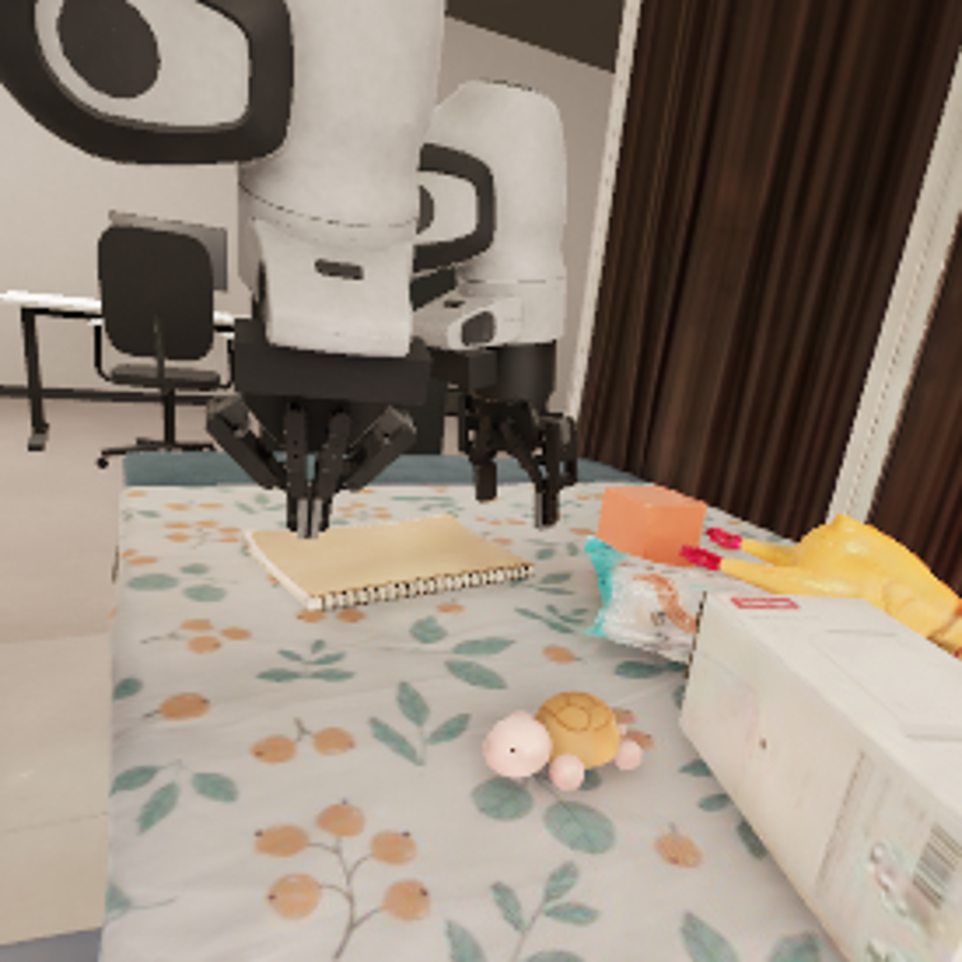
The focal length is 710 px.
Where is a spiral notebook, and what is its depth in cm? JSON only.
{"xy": [446, 561], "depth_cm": 60.3}
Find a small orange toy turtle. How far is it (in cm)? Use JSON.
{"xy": [589, 739], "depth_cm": 35.5}
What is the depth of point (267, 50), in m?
0.27
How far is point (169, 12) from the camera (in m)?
0.25
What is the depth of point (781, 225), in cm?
92.1
